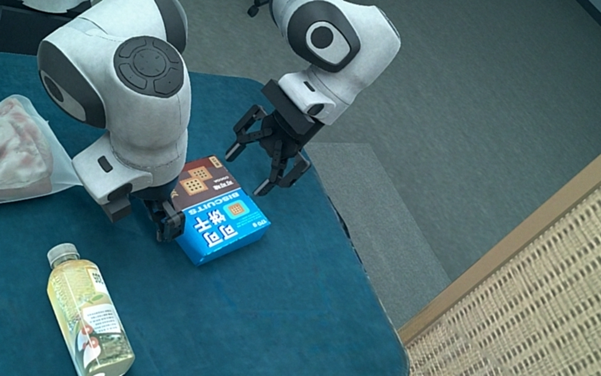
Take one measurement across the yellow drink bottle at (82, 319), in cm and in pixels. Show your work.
Actual span ≈ 6.8 cm
Edges: (60, 328), (114, 307)
Span in pixels = √((114 - 60)² + (328 - 307)²) = 58 px
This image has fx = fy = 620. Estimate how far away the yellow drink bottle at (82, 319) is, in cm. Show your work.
Distance from the camera = focal length × actual span / span in pixels = 620 × 6.8 / 58 = 72.7 cm
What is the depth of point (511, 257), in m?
0.967
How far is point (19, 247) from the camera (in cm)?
81.5
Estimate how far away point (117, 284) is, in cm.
84.8
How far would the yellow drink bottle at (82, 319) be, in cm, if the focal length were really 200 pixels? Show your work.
Distance from the camera = focal length × actual span / span in pixels = 200 × 6.8 / 58 = 23.4 cm
